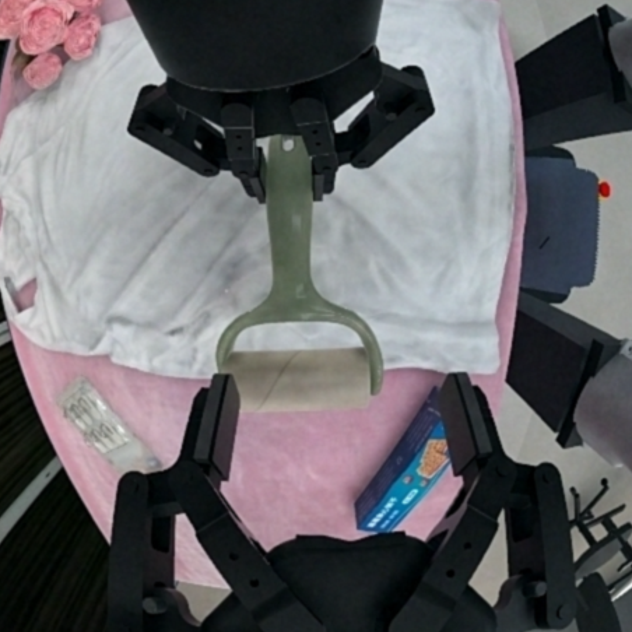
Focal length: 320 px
Estimate depth: the point at [133, 546]. Reply in plain English.
=> The point at [133, 546] sits about 0.067 m away.
Estimate the distance from the camera to the paper roll located at [304, 390]. Reply in plain English.
=> Its depth is about 0.205 m.
How far is the pink artificial roses located at [84, 42] from me, looking through this camera? Reply in plain English.
=> 0.203 m.
Tell me which of the point at [133, 506] and the point at [429, 242] sits nearer to the lens. Reply in plain English.
=> The point at [133, 506], it seems.
Of the point at [139, 164] and the point at [62, 348], which sits deeper in the scene? Reply in plain English.
=> The farther one is the point at [62, 348].
Please report the distance between the lens and the blue box located at [429, 450]. Reply in plain English.
=> The depth is 0.313 m.
The point at [460, 237]: more than 0.14 m from the lens or not? True or false?
=> True
Estimate how far from the lens the point at [403, 190] is. Reply in plain English.
=> It's 0.276 m away.
